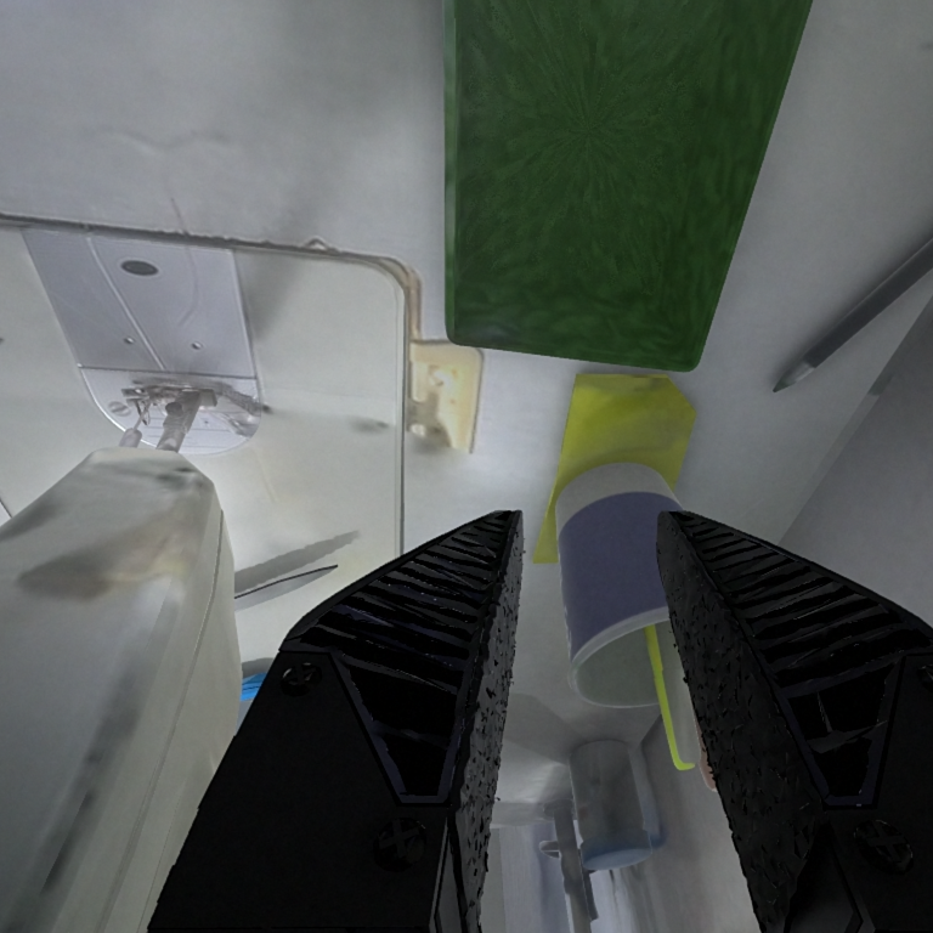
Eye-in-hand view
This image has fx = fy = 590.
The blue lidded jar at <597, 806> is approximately 6 cm in width.
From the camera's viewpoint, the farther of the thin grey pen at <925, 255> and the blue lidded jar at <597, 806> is the blue lidded jar.
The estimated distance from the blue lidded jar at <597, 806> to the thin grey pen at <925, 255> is 49 cm.
